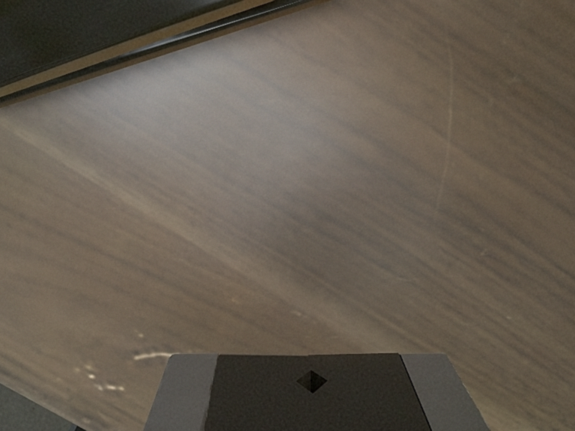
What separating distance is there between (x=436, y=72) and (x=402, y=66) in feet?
0.047

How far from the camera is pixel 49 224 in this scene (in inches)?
10.26

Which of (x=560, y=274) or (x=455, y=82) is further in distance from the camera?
(x=560, y=274)

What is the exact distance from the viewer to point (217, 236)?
0.263m

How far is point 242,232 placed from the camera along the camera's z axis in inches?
10.33

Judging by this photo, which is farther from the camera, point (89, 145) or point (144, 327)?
point (144, 327)

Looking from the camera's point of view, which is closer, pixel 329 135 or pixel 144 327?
pixel 329 135

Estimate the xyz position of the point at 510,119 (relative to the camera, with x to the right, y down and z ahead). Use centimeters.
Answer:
(9.2, -4.0, 25.1)

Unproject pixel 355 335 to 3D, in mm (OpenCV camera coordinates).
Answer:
(31, 55, 276)

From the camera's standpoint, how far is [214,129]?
0.823 feet

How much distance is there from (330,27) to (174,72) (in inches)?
2.58

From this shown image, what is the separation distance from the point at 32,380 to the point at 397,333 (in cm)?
17.0

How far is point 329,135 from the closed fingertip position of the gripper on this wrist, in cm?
19.2

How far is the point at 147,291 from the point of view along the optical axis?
0.882ft

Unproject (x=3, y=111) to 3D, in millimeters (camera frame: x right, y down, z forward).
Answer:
(-118, -43, 248)

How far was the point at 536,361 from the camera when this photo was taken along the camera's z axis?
0.280 metres

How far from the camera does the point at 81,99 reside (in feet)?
0.811

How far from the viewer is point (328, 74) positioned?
0.806 ft

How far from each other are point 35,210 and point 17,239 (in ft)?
0.053

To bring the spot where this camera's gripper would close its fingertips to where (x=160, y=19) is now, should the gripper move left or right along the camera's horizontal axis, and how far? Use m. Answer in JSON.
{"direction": "left", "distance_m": 0.042}

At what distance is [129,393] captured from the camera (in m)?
0.282

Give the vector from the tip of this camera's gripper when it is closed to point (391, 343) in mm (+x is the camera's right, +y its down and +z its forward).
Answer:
(45, 37, 207)

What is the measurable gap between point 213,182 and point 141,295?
2.43 inches

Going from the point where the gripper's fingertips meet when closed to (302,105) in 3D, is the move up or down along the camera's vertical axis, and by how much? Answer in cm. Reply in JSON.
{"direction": "up", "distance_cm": 6.7}

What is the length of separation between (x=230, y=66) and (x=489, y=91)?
10.6 cm
